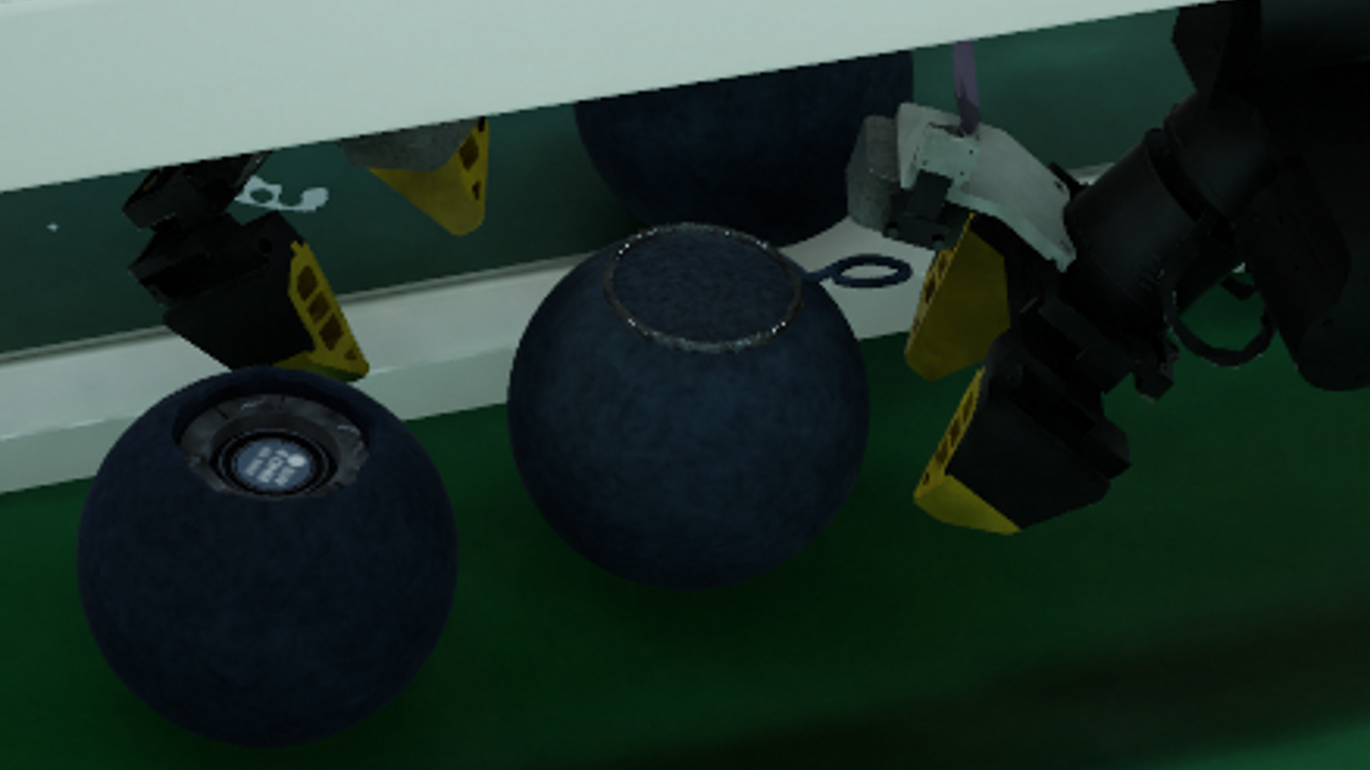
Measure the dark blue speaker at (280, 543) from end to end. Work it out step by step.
Actual size: about 12.9 cm
Endpoints: (131, 693), (401, 423)
Size in pixels = sqrt((401 - 131)^2 + (693 - 423)^2) = 382 px
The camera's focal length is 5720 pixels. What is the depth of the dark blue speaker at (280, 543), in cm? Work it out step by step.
Distance = focal length * actual size / size in pixels = 5720 * 12.9 / 382 = 193.2 cm
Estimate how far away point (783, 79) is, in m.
2.12
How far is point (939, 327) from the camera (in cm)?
211.4
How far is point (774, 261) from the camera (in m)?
2.05
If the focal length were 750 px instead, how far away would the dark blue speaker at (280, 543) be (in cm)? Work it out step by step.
Distance = focal length * actual size / size in pixels = 750 * 12.9 / 382 = 25.3 cm
